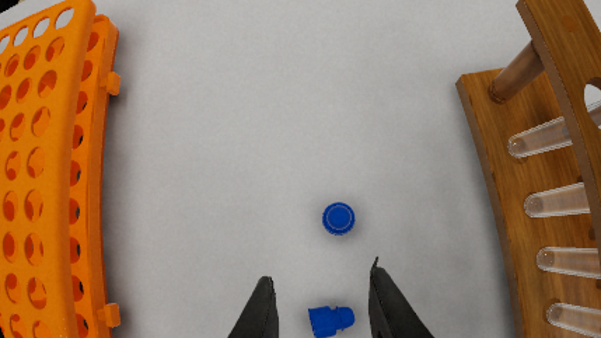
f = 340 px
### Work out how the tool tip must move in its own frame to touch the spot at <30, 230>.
left 0.147 meters, down 0.012 meters and forward 0.025 meters

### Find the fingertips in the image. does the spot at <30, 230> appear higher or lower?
higher

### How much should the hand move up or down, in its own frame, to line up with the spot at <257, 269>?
down 0.047 meters

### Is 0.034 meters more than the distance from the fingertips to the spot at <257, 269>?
no

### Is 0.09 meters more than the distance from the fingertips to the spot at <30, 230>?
no

